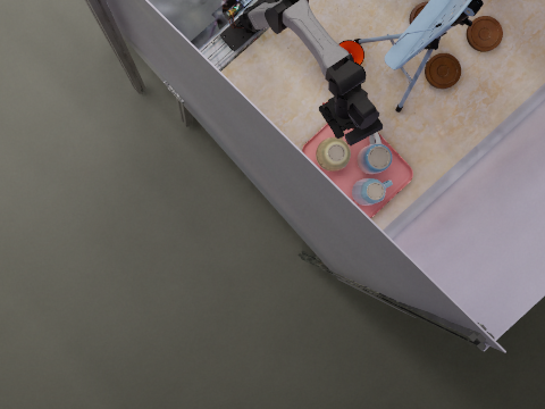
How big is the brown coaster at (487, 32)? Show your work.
Actual size ≈ 11.3 cm
Edges: (484, 15), (484, 51)
Size in pixels = 51 - 15 = 36 px
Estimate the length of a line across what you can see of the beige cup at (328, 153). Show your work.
Actual size ≈ 10.3 cm
Edges: (315, 153), (350, 153)
Size in pixels = 350 - 315 = 35 px
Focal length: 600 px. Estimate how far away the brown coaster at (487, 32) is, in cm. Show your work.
Distance from the camera = focal length * actual size / size in pixels = 600 * 11.3 / 36 = 188.3 cm
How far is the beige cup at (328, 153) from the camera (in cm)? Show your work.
Distance from the camera = focal length * actual size / size in pixels = 600 * 10.3 / 35 = 176.6 cm
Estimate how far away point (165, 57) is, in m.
1.52
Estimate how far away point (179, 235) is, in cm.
263.5
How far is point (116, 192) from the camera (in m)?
2.63
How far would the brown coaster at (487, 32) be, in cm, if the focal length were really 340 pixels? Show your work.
Distance from the camera = focal length * actual size / size in pixels = 340 * 11.3 / 36 = 106.7 cm
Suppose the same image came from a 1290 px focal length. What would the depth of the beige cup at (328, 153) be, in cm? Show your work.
Distance from the camera = focal length * actual size / size in pixels = 1290 * 10.3 / 35 = 379.6 cm
